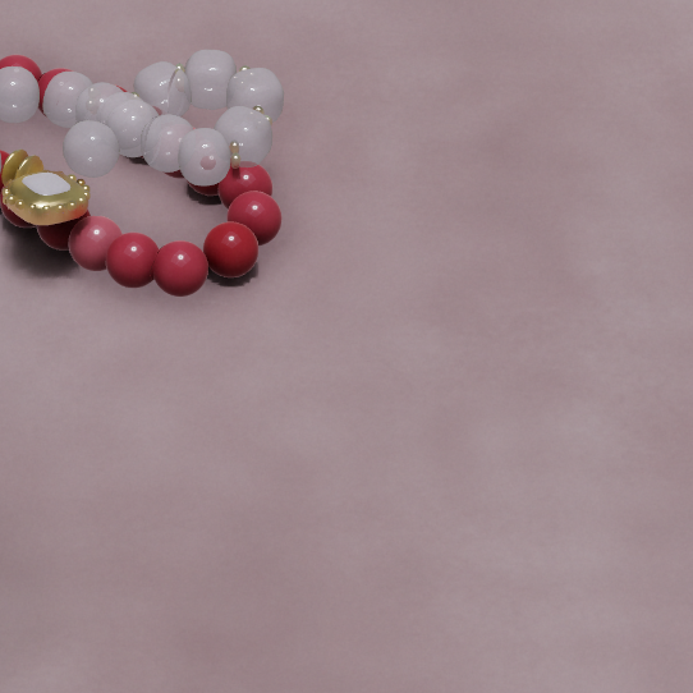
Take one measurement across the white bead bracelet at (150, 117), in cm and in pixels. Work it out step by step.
True span ~ 4.4 cm
Endpoints: (48, 117), (277, 117)
Span in the image = 277 - 48 = 229 px
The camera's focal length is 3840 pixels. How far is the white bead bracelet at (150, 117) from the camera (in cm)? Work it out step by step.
Depth = focal length * true span / span in the image = 3840 * 4.4 / 229 = 73.8 cm
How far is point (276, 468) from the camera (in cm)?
66.7
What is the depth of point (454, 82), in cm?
74.3
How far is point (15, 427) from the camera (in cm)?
67.6
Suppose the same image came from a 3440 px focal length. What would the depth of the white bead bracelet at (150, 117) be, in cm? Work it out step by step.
Depth = focal length * true span / span in the image = 3440 * 4.4 / 229 = 66.1 cm
